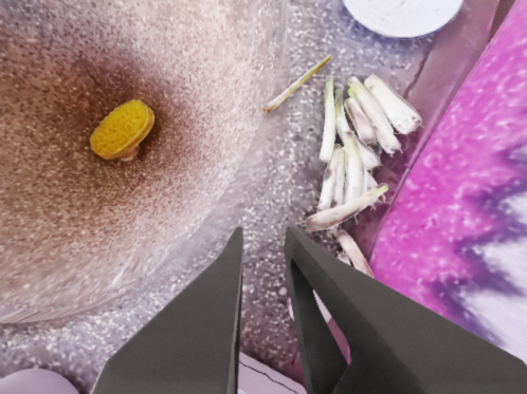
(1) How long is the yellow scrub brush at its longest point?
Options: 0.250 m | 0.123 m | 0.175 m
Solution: 0.123 m
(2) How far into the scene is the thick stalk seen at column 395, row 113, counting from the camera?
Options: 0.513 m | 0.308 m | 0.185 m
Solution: 0.185 m
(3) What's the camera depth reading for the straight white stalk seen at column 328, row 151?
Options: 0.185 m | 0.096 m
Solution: 0.185 m
